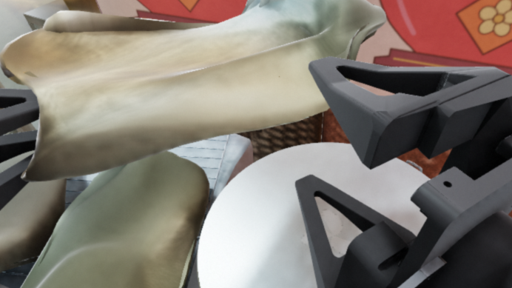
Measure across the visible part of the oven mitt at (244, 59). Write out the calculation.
Actual span ≈ 20.9 cm
Endpoints: (37, 100), (372, 35)
Span in the image = √((372 − 37)² + (100 − 35)²) = 341 px
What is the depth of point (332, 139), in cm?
71.6
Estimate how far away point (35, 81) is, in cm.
18.7
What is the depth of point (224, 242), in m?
0.405
